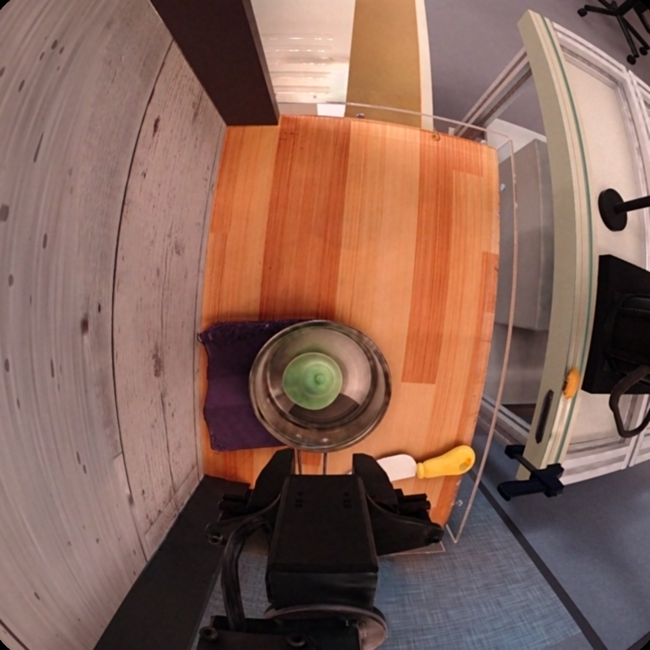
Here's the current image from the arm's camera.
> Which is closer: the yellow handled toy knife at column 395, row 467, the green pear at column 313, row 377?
green pear
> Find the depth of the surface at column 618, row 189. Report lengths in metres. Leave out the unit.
0.271
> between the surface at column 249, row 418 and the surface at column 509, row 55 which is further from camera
surface at column 509, row 55
